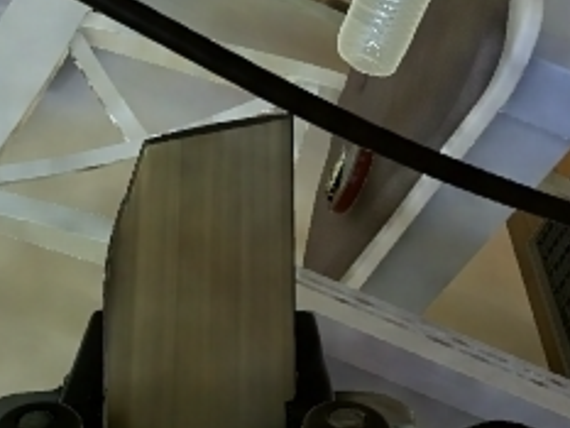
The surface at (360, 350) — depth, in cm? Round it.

About 59 centimeters.

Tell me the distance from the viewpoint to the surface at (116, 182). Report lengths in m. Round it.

About 1.33 meters.

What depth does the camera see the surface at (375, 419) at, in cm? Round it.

About 12 centimeters.

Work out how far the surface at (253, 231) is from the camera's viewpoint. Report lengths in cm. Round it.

About 14 centimeters.

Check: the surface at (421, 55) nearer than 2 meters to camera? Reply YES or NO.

YES.

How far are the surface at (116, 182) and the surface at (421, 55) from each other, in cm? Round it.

About 69 centimeters.

